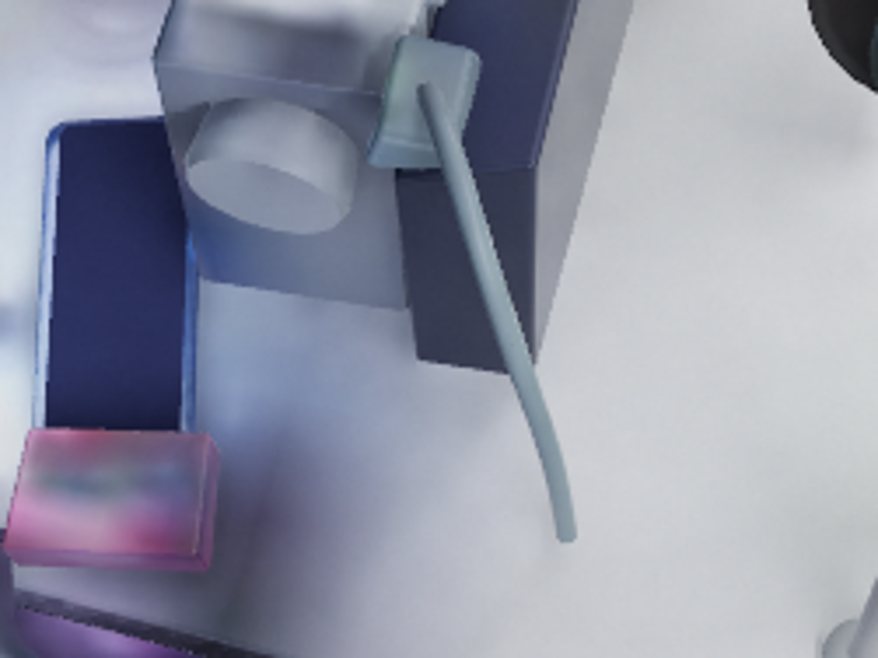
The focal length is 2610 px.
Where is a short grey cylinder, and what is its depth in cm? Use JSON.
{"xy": [267, 138], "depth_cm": 104.2}
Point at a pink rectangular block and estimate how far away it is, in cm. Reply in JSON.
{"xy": [68, 505], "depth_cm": 117.6}
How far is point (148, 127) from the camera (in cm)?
126.2
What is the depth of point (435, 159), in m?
1.002
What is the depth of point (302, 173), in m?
1.041
